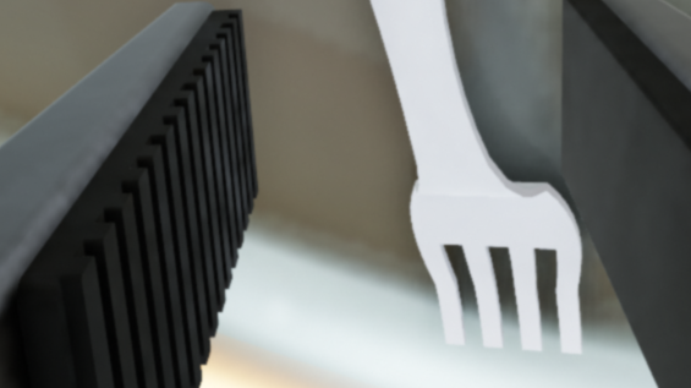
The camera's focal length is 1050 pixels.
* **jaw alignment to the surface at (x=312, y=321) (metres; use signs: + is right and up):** [-0.015, -0.060]
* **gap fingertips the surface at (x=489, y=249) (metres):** 0.065
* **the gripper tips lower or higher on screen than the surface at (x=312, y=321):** higher
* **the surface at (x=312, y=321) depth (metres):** 0.188
